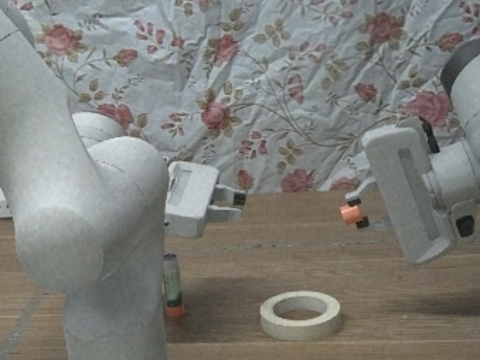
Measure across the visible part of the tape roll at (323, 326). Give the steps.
True size: about 11.2 cm
Opposite edges: (260, 320), (339, 312)
Apparent size = sqrt((339 - 260)^2 + (320 - 312)^2) = 79 px
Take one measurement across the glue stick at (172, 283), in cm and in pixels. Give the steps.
True size: about 9.9 cm
Opposite edges: (169, 253), (176, 317)
Apparent size = sqrt((176 - 169)^2 + (317 - 253)^2) = 64 px
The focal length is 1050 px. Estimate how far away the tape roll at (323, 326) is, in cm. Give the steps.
Depth = focal length * true size / apparent size = 1050 * 11.2 / 79 = 148.9 cm
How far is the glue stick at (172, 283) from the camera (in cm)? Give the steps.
Depth = focal length * true size / apparent size = 1050 * 9.9 / 64 = 162.4 cm
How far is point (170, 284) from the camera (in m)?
1.577
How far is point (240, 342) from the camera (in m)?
1.499
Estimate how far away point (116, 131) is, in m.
1.440
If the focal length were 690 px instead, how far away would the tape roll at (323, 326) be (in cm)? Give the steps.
Depth = focal length * true size / apparent size = 690 * 11.2 / 79 = 97.8 cm
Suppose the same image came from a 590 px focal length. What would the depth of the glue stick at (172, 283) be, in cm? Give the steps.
Depth = focal length * true size / apparent size = 590 * 9.9 / 64 = 91.3 cm
